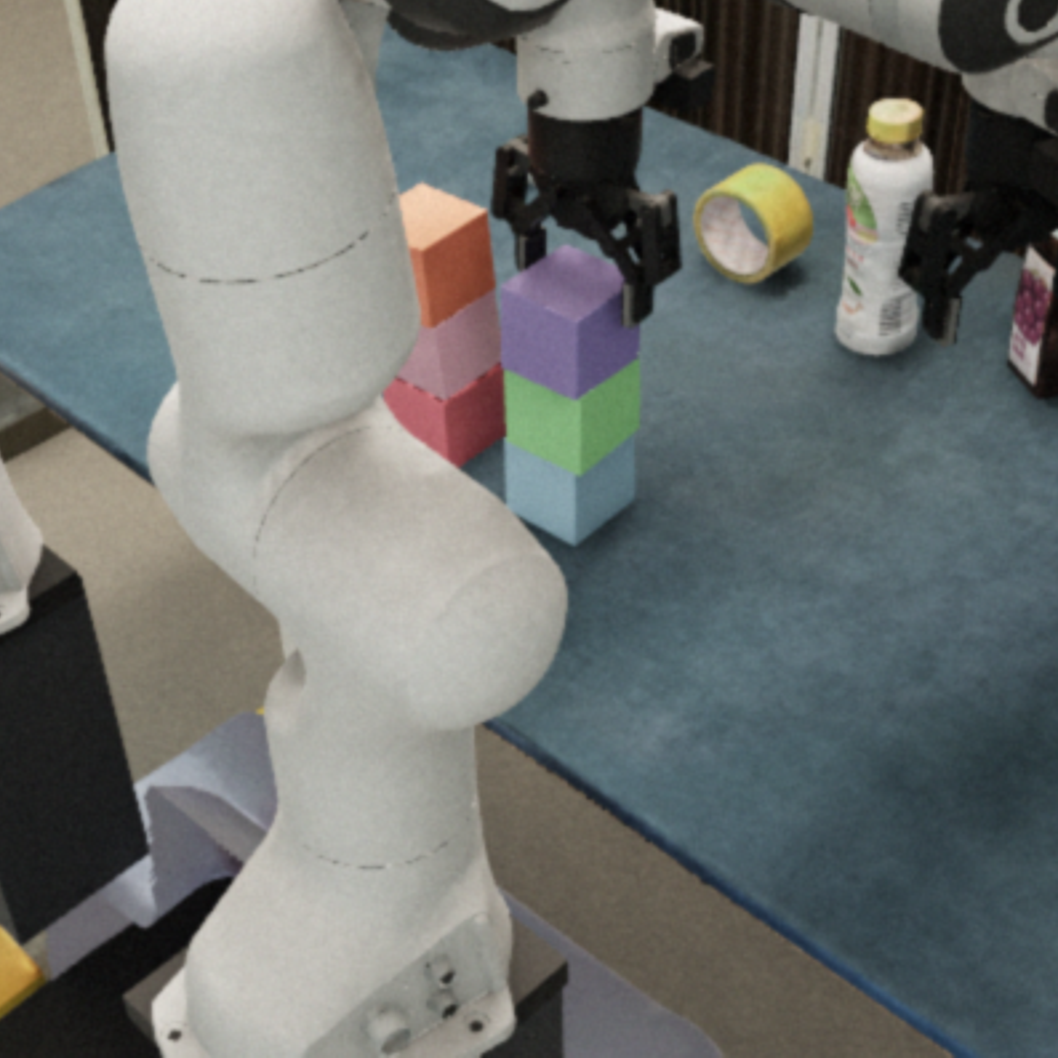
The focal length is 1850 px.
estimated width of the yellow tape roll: 0.10 m.
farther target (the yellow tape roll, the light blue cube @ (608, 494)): The yellow tape roll.
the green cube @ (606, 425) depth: 1.34 m.
